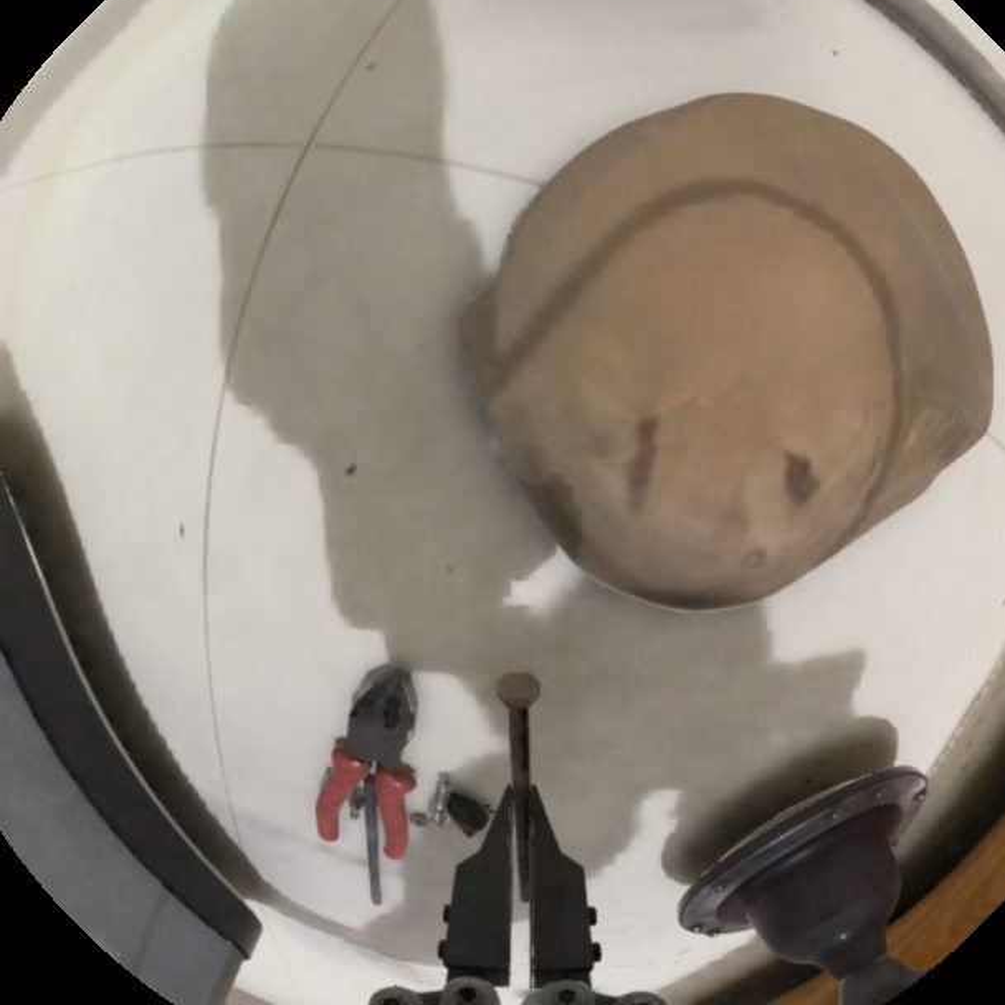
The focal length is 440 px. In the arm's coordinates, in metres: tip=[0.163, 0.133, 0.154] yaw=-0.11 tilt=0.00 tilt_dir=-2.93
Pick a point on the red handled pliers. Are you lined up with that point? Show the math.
Red handled pliers: at (381, 736)
Where the gripper would land: (525, 648)
Offset right in the image ≈ -0.072 m
Offset up in the image ≈ -0.051 m
Image right, in the arm's axes = (cos(yaw), sin(yaw)) = (cos(-0.11), sin(-0.11)) = (0.994, -0.110)
Image up, in the arm's axes = (-sin(yaw), cos(yaw)) = (0.110, 0.994)
Move = offset right · image right + offset up · image up = -0.072 · (0.994, -0.110) + (-0.051) · (0.110, 0.994) = (-0.077, -0.043) m
Target = tip + move = (0.163, 0.133) + (-0.077, -0.043) = (0.086, 0.090) m
Distance to move = √((-0.077)² + (-0.043)²) = 0.088 m
Lined up (within 0.02 m)? 0.088 ≥ 0.02, so no
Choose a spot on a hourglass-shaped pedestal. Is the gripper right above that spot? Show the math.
Hourglass-shaped pedestal: at (787, 838)
Where the gripper would land: (525, 648)
Offset right in the image ≈ 0.143 m
Offset up in the image ≈ -0.117 m
Image right, in the arm's axes = (cos(yaw), sin(yaw)) = (cos(-0.11), sin(-0.11)) = (0.994, -0.110)
Image up, in the arm's axes = (-sin(yaw), cos(yaw)) = (0.110, 0.994)
Move = offset right · image right + offset up · image up = 0.143 · (0.994, -0.110) + (-0.117) · (0.110, 0.994) = (0.129, -0.132) m
Target = tip + move = (0.163, 0.133) + (0.129, -0.132) = (0.292, 0.001) m
Distance to move = √(0.129² + (-0.132)²) = 0.185 m
Lined up (within 0.02 m)? 0.185 ≥ 0.02, so no
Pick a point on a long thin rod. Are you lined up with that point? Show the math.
Long thin rod: at (374, 842)
Where the gripper would land: (525, 648)
Offset right in the image ≈ -0.100 m
Offset up in the image ≈ -0.165 m
Image right, in the arm's axes = (cos(yaw), sin(yaw)) = (cos(-0.11), sin(-0.11)) = (0.994, -0.110)
Image up, in the arm's axes = (-sin(yaw), cos(yaw)) = (0.110, 0.994)
Move = offset right · image right + offset up · image up = -0.100 · (0.994, -0.110) + (-0.165) · (0.110, 0.994) = (-0.118, -0.153) m
Target = tip + move = (0.163, 0.133) + (-0.118, -0.153) = (0.045, -0.020) m
Distance to move = √((-0.118)² + (-0.153)²) = 0.193 m
Lined up (within 0.02 m)? 0.193 ≥ 0.02, so no
